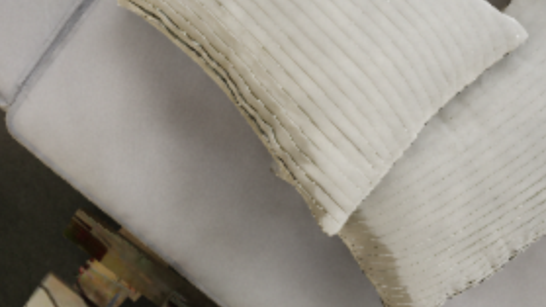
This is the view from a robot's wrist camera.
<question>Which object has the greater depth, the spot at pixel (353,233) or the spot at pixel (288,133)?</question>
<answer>the spot at pixel (353,233)</answer>
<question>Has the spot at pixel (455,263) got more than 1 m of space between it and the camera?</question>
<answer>no</answer>
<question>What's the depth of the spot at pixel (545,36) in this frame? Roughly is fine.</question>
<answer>0.55 m</answer>
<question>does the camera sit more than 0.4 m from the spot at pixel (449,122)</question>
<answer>yes</answer>
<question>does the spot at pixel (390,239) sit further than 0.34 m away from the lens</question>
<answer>yes</answer>
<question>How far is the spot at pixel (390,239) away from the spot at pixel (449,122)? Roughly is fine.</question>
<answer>0.14 m</answer>
